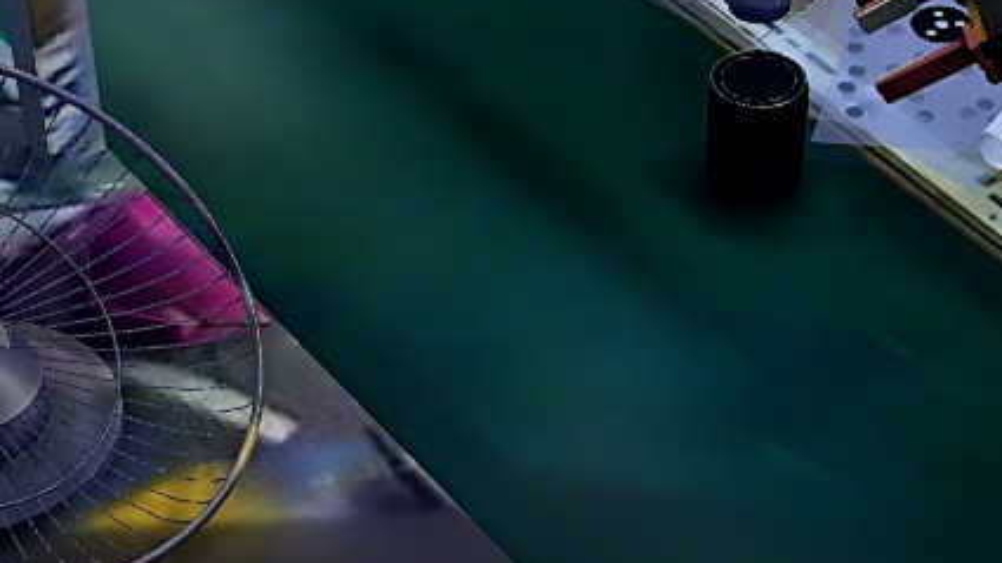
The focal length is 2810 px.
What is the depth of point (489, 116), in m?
2.020
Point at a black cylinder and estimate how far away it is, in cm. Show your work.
Position in the image: (757, 114)
Opposite edges: (756, 50), (756, 201)
Apparent size = 201 - 50 = 151 px
Real size: about 10.5 cm
Depth = focal length * real size / apparent size = 2810 * 10.5 / 151 = 195.4 cm
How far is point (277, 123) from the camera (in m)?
2.012
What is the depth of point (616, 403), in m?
1.786
